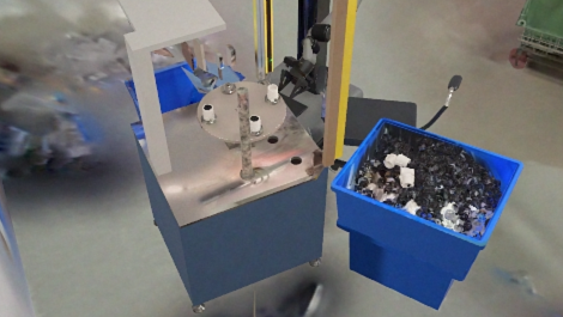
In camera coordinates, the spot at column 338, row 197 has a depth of 2.34 meters.
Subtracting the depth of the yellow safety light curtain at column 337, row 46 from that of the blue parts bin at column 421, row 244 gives 0.38 meters.
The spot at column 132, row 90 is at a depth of 3.08 meters.
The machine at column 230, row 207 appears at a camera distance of 2.13 meters.
